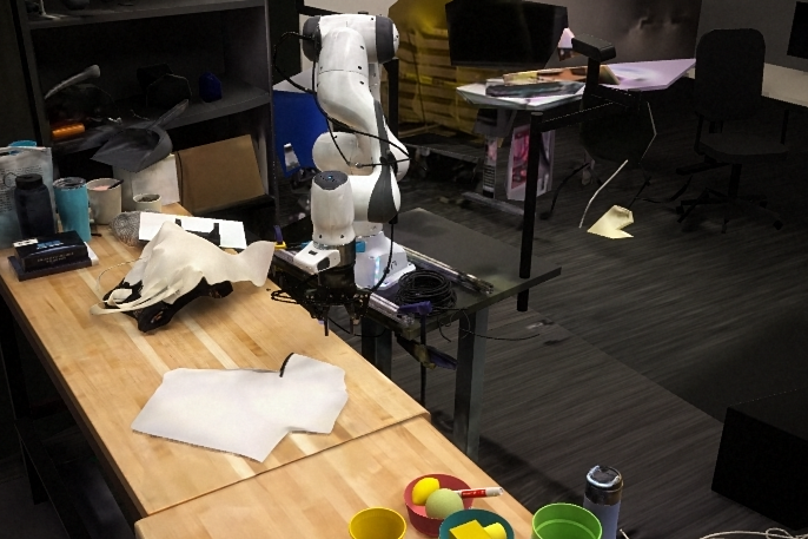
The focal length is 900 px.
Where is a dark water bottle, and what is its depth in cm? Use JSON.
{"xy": [34, 216], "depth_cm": 246.6}
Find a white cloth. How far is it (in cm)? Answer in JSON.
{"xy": [176, 413], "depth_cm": 181.9}
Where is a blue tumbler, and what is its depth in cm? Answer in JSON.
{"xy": [73, 216], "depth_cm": 253.1}
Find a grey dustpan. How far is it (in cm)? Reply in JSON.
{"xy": [153, 142], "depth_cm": 289.6}
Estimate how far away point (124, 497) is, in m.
1.732
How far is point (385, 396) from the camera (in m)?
1.899
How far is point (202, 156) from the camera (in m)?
3.397
